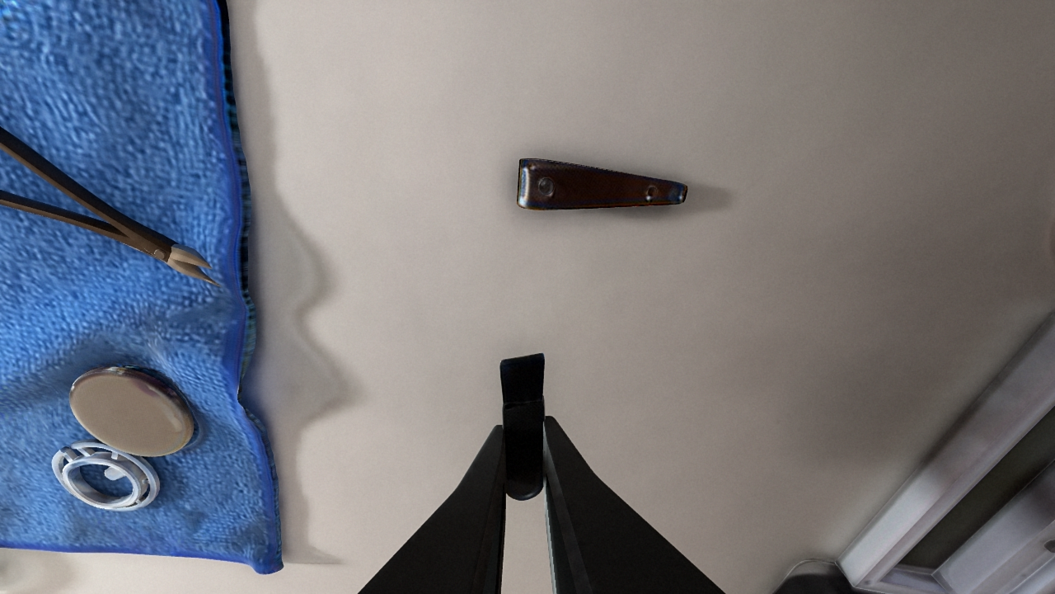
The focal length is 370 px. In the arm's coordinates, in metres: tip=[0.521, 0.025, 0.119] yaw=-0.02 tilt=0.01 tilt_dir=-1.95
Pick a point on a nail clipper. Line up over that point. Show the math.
Nail clipper: at (632, 190)
Where the gripper would land: (522, 369)
Offset right in the picture ≈ 0.034 m
Offset up in the picture ≈ 0.067 m
Picture right, in the arm's axes = (cos(yaw), sin(yaw)) = (cos(-0.02), sin(-0.02)) = (1.000, -0.020)
Picture up, in the arm's axes = (-sin(yaw), cos(yaw)) = (0.020, 1.000)
Move = offset right × picture right + offset up × picture up = 0.034 × (1.000, -0.020) + 0.067 × (0.020, 1.000) = (0.035, 0.066) m
New position = tip + move = (0.521, 0.025) + (0.035, 0.066) = (0.556, 0.091) m
Length of the move = √(0.035² + 0.066²) = 0.075 m
Lined up to begin with (within 0.02 m)? 0.075 ≥ 0.02, so no
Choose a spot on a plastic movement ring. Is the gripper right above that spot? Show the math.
Plastic movement ring: at (129, 464)
Where the gripper would land: (522, 369)
Offset right in the picture ≈ -0.158 m
Offset up in the picture ≈ -0.039 m
Picture right, in the arm's axes = (cos(yaw), sin(yaw)) = (cos(-0.02), sin(-0.02)) = (1.000, -0.020)
Picture up, in the arm's axes = (-sin(yaw), cos(yaw)) = (0.020, 1.000)
Move = offset right × picture right + offset up × picture up = -0.158 × (1.000, -0.020) + (-0.039) × (0.020, 1.000) = (-0.159, -0.036) m
New position = tip + move = (0.521, 0.025) + (-0.159, -0.036) = (0.362, -0.011) m
Length of the move = √((-0.159)² + (-0.036)²) = 0.163 m
Lined up (within 0.02 m)? 0.163 ≥ 0.02, so no
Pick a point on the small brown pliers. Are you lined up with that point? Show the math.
Small brown pliers: at (138, 232)
Where the gripper would land: (522, 369)
Offset right in the picture ≈ -0.112 m
Offset up in the picture ≈ 0.056 m
Picture right, in the arm's axes = (cos(yaw), sin(yaw)) = (cos(-0.02), sin(-0.02)) = (1.000, -0.020)
Picture up, in the arm's axes = (-sin(yaw), cos(yaw)) = (0.020, 1.000)
Move = offset right × picture right + offset up × picture up = -0.112 × (1.000, -0.020) + 0.056 × (0.020, 1.000) = (-0.111, 0.058) m
New position = tip + move = (0.521, 0.025) + (-0.111, 0.058) = (0.410, 0.083) m
Length of the move = √((-0.111)² + 0.058²) = 0.125 m
Lined up (within 0.02 m)? 0.125 ≥ 0.02, so no
